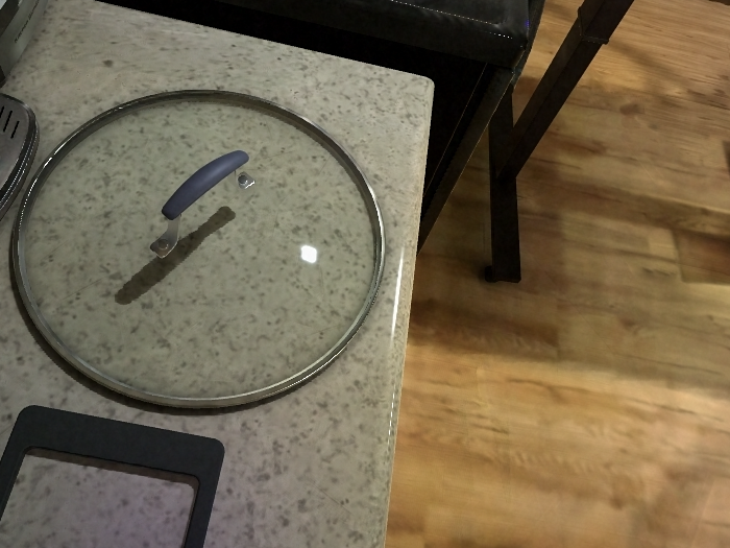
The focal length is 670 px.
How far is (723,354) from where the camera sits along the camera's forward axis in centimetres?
167.4

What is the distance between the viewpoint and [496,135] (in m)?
1.766

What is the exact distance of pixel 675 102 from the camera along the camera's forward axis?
6.789ft

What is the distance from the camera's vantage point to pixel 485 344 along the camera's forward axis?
1.560 m

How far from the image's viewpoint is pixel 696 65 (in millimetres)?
2171

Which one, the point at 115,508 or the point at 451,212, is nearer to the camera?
the point at 115,508

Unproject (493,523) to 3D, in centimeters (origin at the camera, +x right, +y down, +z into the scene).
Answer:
(26.2, 50.9, 137.5)

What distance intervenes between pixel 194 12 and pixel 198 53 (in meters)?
0.068

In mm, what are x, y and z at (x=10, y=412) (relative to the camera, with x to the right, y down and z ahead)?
(-258, 101, 476)

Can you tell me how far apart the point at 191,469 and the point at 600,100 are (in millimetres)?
1866

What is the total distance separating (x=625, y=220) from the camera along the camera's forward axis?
5.951ft

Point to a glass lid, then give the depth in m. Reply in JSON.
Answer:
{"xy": [235, 275], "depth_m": 0.530}

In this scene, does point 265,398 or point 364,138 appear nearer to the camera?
point 265,398

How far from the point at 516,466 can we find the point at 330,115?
1.029 m

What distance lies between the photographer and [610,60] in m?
2.107

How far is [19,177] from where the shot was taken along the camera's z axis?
0.548 m

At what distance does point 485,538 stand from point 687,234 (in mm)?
1015

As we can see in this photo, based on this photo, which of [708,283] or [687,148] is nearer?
[708,283]
